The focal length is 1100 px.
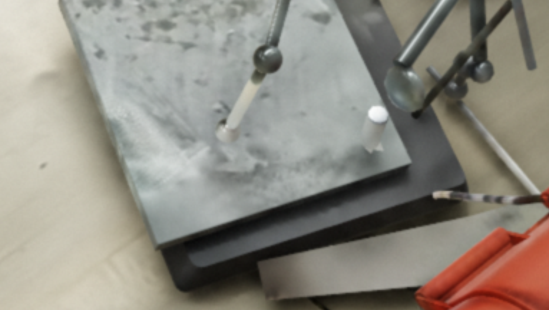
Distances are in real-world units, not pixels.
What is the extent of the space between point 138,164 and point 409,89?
0.451 feet

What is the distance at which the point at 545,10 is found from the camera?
27.26 inches

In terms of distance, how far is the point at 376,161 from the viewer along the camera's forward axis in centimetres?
57.9

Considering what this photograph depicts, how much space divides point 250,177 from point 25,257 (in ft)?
0.385

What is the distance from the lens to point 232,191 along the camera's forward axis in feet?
1.801

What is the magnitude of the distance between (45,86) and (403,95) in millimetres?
188

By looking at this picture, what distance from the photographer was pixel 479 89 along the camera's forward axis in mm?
654

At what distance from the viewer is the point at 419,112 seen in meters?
0.605

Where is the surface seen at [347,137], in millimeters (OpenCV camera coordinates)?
(39, -9, 580)

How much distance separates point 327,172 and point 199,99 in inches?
2.99

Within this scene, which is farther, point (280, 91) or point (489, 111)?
point (489, 111)

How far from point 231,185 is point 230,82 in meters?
0.058

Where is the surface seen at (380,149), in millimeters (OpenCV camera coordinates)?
(55, -3, 570)

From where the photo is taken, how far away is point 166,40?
1.880 feet

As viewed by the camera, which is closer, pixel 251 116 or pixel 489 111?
pixel 251 116

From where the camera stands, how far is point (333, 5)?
611 mm

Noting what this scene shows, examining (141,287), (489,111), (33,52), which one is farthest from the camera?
(489,111)

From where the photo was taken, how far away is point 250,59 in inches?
22.93

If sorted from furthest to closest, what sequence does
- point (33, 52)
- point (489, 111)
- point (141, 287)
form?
point (489, 111), point (33, 52), point (141, 287)

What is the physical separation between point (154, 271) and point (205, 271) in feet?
0.094

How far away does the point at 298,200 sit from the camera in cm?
55.8

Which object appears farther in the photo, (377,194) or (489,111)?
(489,111)

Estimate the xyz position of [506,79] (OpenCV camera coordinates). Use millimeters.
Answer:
(141, -46, 662)
